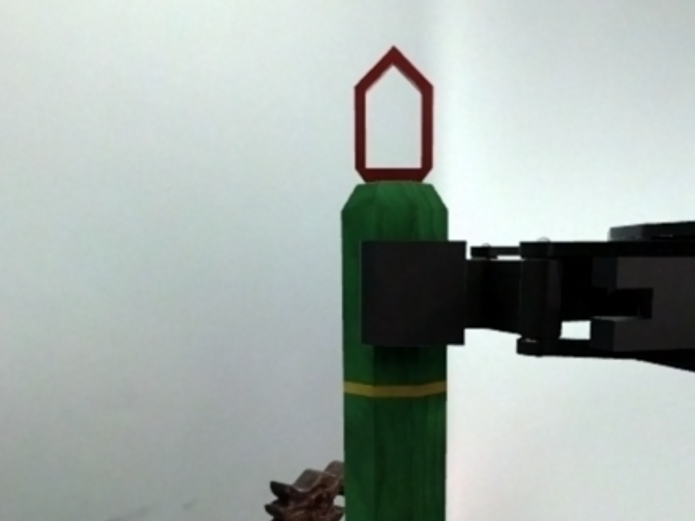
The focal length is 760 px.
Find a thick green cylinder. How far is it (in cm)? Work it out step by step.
Position in the image: (392, 470)
Edges: (343, 435), (447, 435)
Span in the image = 447 − 343 = 104 px
Physical span ≈ 2.0 cm
Depth = focal length × physical span / span in the image = 760 × 2.0 / 104 = 14.6 cm
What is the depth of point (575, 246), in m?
0.114
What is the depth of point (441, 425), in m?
0.145
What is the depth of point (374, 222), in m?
0.135
